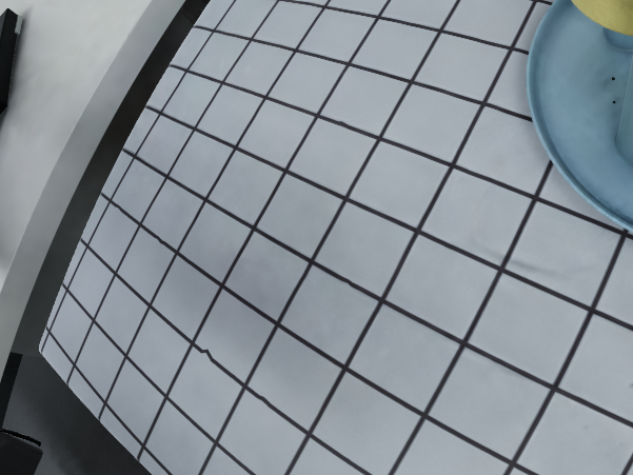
Query: Need depth of the surface at [466, 316] from the camera.
Result: 23.0 cm
Query: Compare the surface at [529, 2] with the blue cup stand at [615, 112]: which one is closer to the camera?
Result: the blue cup stand at [615, 112]
Query: I'm wondering how far the surface at [466, 316] is from the blue cup stand at [615, 112].
Result: 12.7 cm
Query: From the camera, how far is the surface at [269, 418]?
Result: 26.3 cm
Query: What depth would a depth sensor at the camera report for the surface at [339, 433]?
Result: 24.3 cm
